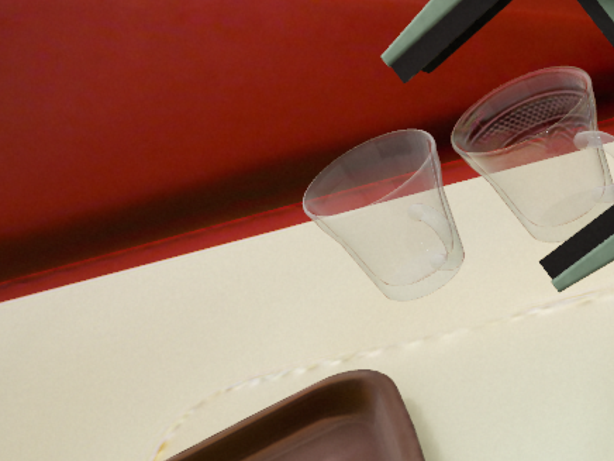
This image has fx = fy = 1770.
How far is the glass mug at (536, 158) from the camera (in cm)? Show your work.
Physical size ≈ 7.1 cm
Opposite edges: (495, 190), (596, 113)
Size in pixels = sqrt((596 - 495)^2 + (190 - 113)^2) = 127 px
Distance = focal length * physical size / size in pixels = 1770 * 7.1 / 127 = 99.0 cm
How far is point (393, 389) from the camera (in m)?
0.919
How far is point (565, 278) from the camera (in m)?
0.575
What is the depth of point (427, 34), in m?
0.580
